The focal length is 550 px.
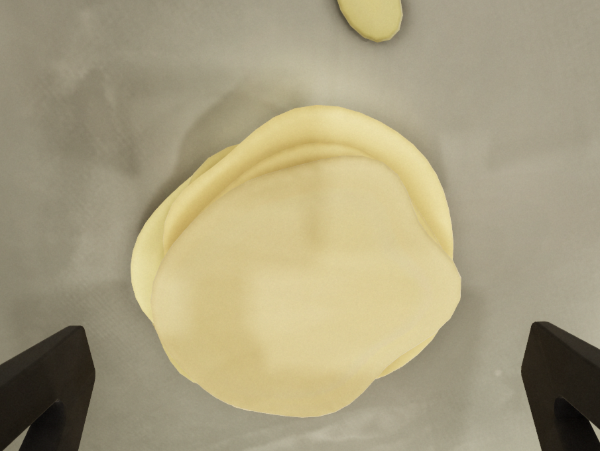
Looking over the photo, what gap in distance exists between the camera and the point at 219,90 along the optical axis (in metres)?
0.14

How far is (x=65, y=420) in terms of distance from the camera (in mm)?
103

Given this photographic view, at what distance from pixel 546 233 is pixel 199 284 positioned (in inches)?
3.86

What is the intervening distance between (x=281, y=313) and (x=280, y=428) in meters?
0.08

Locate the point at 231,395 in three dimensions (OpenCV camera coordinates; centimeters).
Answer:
(-1.7, 4.3, 14.1)

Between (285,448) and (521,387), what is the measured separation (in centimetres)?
8.5

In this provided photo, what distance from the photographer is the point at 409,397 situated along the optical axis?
0.19 metres

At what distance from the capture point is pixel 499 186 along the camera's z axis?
150mm

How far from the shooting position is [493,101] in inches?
5.44

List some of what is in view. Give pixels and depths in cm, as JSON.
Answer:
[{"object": "yellow dough disc", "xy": [254, 316], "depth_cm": 13.2}]

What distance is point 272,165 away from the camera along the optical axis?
0.12m

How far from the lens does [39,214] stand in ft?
0.50

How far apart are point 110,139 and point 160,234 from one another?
0.03 meters

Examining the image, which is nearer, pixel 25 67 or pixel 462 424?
pixel 25 67

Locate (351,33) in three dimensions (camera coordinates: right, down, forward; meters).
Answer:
(0.012, -0.045, 0.130)

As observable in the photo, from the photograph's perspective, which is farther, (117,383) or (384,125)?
(117,383)

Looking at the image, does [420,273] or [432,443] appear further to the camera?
[432,443]

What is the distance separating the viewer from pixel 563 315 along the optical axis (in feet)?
0.56
